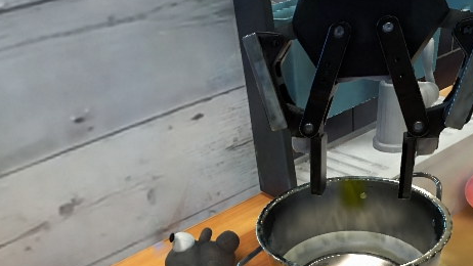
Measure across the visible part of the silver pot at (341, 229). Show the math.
Actual span ≈ 12.4 cm
Edge pixels: (238, 262), (441, 250)
Span in the image = √((441 - 238)² + (262 - 250)²) = 203 px
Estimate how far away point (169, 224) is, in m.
0.473
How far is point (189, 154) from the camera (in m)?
0.460
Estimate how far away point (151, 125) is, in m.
0.428
